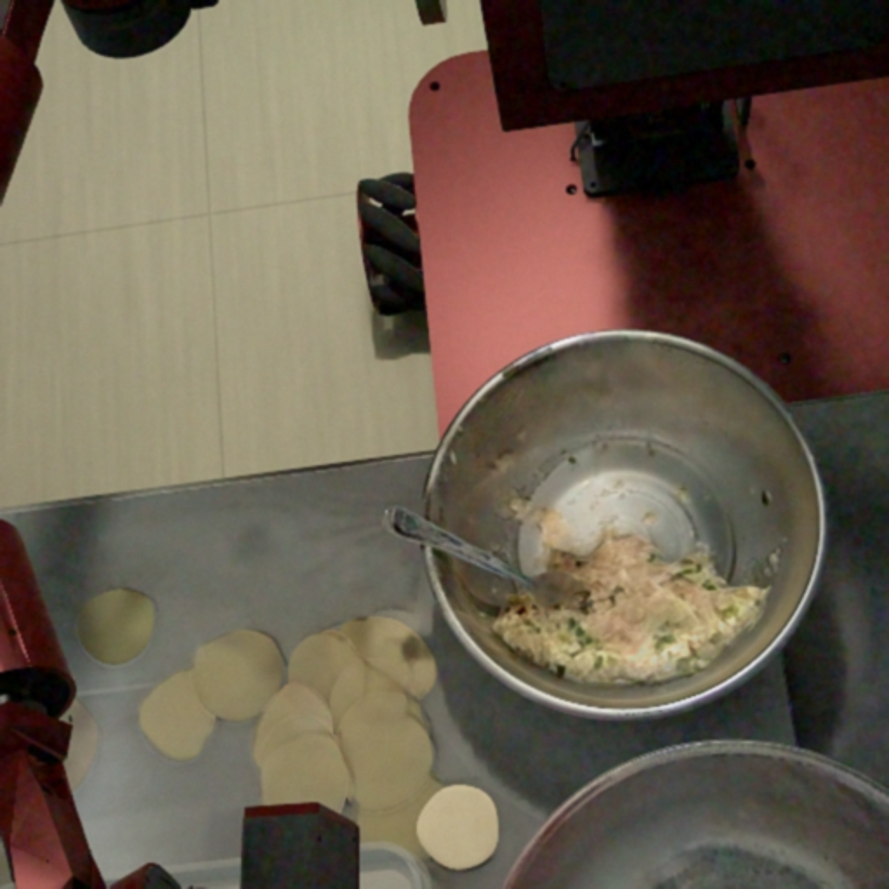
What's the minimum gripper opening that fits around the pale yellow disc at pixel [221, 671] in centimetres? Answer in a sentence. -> In reality, the pale yellow disc at pixel [221, 671] is 6.4 centimetres wide.
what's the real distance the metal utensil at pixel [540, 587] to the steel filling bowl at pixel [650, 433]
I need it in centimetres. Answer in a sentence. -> The distance separating the metal utensil at pixel [540, 587] and the steel filling bowl at pixel [650, 433] is roughly 14.0 centimetres.
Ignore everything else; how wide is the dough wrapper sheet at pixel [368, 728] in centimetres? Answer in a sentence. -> The dough wrapper sheet at pixel [368, 728] has a width of 5.9 centimetres.
